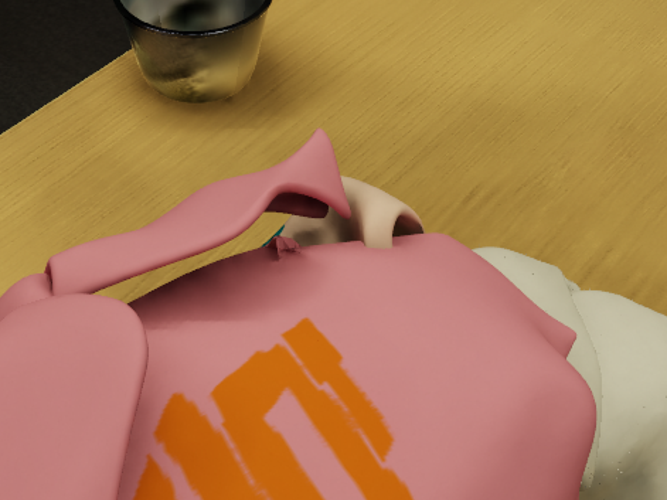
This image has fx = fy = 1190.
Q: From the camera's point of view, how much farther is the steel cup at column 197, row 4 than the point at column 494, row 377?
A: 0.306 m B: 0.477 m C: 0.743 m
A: A
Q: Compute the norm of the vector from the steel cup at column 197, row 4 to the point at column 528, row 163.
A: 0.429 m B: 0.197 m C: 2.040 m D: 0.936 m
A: B
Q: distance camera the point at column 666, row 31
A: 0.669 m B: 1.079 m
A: A
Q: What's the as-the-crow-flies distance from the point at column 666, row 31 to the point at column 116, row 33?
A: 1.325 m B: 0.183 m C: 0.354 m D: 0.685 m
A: A
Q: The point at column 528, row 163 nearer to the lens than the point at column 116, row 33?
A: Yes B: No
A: A
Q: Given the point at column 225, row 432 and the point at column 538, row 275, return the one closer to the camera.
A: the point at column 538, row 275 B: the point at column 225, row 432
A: B
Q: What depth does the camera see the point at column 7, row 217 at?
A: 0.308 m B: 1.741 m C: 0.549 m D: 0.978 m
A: C
